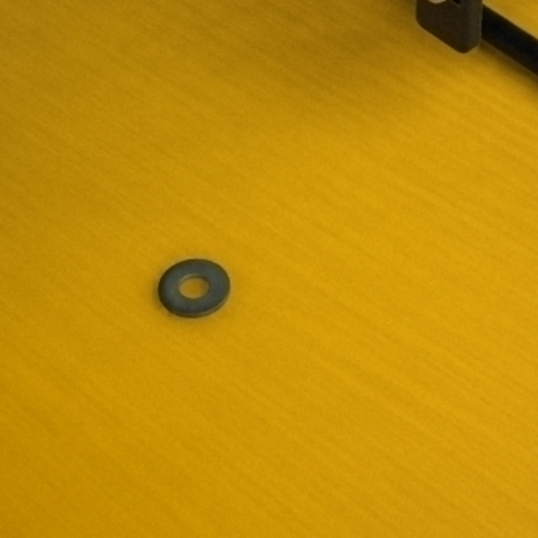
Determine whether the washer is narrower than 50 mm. Yes.
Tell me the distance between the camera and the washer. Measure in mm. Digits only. 684
